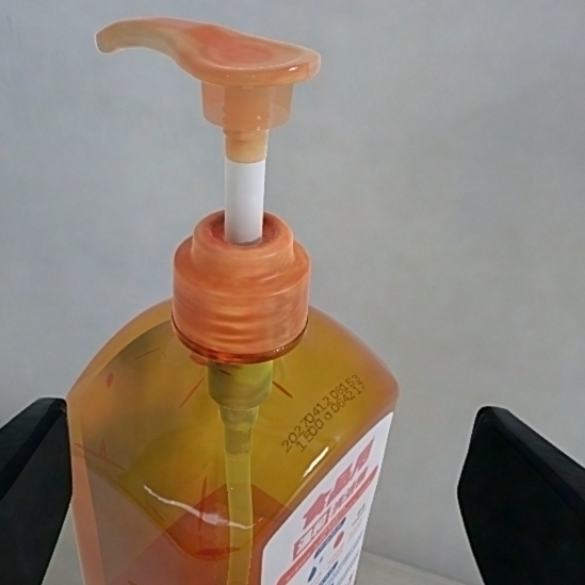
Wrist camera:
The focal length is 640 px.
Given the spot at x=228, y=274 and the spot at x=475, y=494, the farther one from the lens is the spot at x=228, y=274.
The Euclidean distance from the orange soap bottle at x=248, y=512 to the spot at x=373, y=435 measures 5 cm.
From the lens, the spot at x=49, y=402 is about 12 cm away.
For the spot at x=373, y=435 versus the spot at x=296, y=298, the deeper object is the spot at x=373, y=435.
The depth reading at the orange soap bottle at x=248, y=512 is 15 cm.
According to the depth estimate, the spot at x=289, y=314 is 16 cm from the camera.
